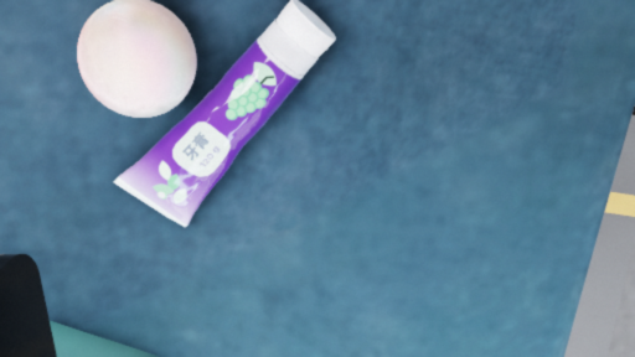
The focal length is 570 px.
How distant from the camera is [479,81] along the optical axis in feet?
1.132

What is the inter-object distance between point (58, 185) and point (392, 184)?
0.220 meters

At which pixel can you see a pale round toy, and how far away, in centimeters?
(123, 41), 28.1 centimeters

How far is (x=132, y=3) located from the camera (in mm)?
292

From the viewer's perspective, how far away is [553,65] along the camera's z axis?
0.341 metres

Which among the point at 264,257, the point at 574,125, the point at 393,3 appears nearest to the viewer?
the point at 393,3

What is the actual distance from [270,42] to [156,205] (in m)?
0.135

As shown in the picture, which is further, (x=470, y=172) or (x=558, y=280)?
(x=558, y=280)

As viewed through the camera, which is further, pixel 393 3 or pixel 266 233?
pixel 266 233

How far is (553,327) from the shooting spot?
40.7 cm

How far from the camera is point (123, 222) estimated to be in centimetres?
38.3

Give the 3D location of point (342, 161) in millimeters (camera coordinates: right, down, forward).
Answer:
(16, -11, 365)

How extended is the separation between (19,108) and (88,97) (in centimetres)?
4.6

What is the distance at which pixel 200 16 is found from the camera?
0.335m

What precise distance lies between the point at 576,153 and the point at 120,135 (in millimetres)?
290

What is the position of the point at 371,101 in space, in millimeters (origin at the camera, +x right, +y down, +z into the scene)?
(33, -48, 351)

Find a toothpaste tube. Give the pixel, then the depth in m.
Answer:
(213, 134), 0.332 m

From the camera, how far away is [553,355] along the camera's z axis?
1.363 ft

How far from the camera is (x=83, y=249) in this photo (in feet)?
1.283
